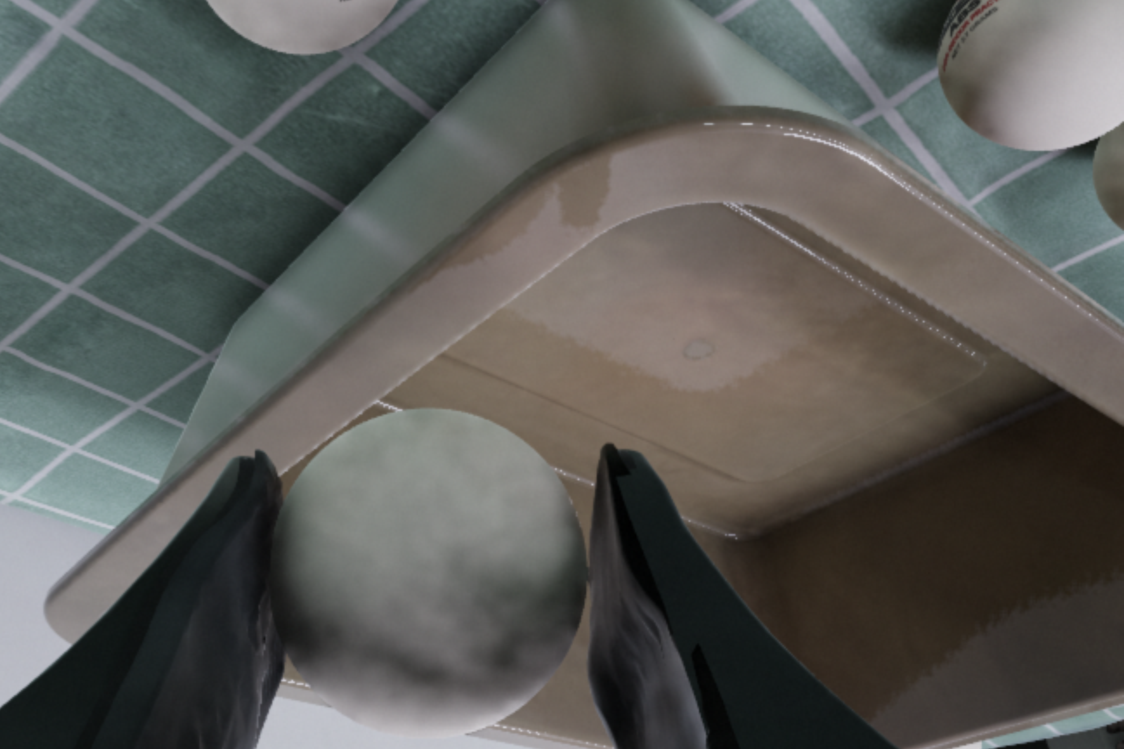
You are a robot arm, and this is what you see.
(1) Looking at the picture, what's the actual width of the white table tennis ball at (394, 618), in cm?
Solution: Something like 3.8 cm.
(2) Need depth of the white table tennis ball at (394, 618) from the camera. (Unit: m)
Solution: It's 0.109 m away.
